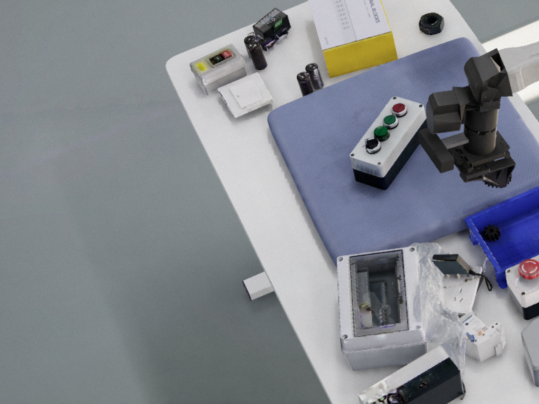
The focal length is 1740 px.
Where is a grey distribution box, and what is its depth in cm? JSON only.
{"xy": [366, 278], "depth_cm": 306.2}
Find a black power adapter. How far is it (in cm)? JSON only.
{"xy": [458, 265], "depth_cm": 309.1}
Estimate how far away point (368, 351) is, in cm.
300.8
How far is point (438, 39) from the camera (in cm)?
357.6
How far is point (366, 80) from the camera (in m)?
3.478
